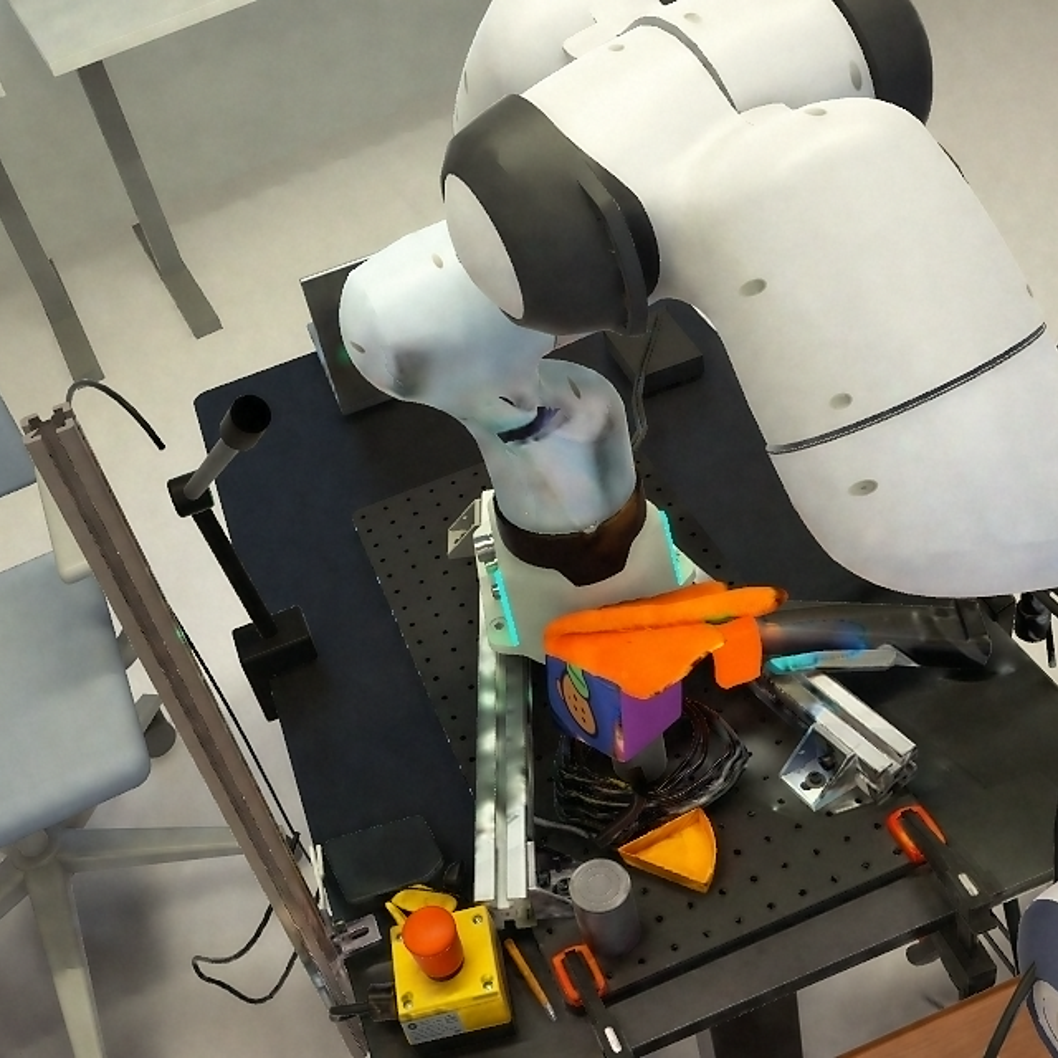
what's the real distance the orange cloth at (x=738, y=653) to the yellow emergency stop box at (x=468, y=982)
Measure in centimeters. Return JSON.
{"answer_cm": 32}
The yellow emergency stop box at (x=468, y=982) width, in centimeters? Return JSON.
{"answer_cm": 10}
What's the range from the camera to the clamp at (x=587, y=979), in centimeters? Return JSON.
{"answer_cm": 89}
